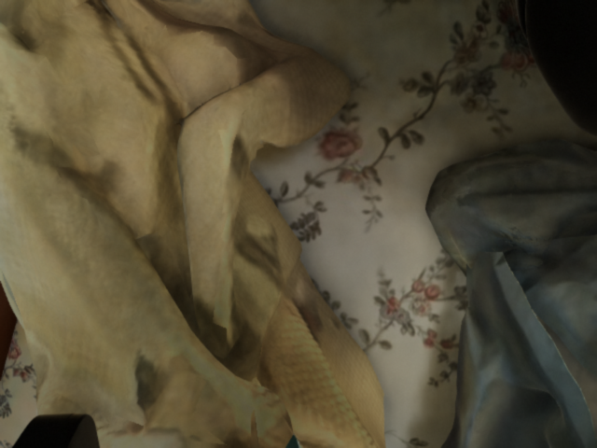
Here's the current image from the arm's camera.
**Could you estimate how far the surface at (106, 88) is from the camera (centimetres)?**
16.6 centimetres

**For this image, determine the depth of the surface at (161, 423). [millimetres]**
139 millimetres

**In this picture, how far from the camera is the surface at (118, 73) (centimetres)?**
17.3 centimetres

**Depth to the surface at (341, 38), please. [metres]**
0.274 metres

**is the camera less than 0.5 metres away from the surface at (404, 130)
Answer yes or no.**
Yes

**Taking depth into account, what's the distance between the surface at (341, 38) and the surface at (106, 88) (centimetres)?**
15.4 centimetres

